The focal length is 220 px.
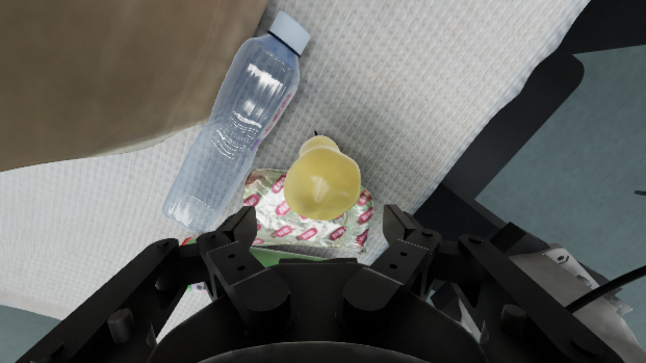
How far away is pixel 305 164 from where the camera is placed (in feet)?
0.62

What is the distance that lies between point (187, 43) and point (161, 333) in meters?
0.49

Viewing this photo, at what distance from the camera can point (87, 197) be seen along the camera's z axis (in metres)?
0.29

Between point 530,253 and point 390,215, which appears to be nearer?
point 390,215

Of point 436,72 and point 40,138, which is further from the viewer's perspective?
point 436,72

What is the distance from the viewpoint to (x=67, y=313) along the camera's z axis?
0.38m

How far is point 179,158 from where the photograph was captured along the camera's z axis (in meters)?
0.27

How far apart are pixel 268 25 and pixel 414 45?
0.479 feet

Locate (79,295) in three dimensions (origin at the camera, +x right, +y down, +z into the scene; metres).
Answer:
(-0.399, 0.188, 0.359)

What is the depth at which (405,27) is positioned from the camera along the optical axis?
0.717 ft

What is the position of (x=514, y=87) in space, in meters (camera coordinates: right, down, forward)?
(0.206, -0.100, 0.240)

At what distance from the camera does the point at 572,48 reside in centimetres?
47.0

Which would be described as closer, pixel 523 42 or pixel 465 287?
pixel 465 287

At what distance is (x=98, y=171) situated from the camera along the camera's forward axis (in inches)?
10.94

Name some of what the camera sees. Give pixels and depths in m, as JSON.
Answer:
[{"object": "yellow pear", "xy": [327, 174], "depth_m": 0.184}, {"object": "clear plastic bottle", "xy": [234, 145], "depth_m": 0.209}]

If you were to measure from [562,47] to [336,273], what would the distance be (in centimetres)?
72.8

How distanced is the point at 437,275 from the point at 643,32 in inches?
23.70

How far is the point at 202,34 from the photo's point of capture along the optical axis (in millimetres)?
134
